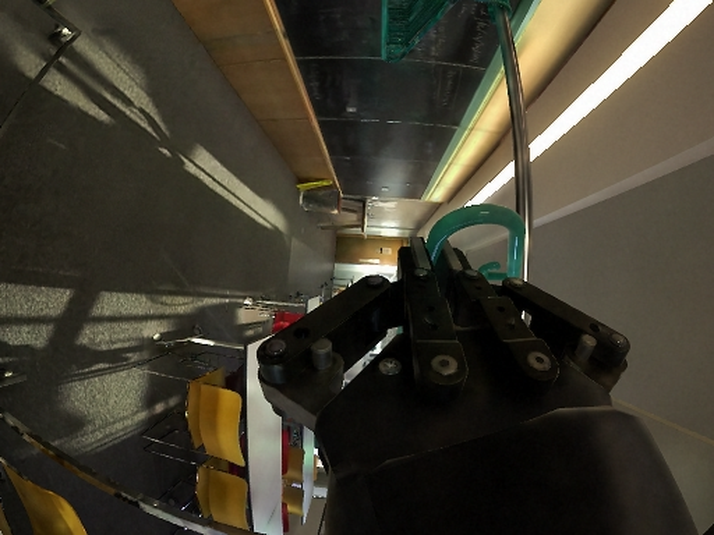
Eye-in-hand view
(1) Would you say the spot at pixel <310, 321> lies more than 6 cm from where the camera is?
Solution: yes
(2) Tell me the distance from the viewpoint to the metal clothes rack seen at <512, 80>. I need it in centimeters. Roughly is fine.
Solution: 39
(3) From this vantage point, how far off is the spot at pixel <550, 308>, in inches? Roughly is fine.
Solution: 4
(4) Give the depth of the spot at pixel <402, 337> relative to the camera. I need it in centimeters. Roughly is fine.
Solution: 9
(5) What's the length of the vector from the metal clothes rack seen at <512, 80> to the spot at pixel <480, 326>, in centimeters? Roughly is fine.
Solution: 47
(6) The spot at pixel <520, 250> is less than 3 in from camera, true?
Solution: no
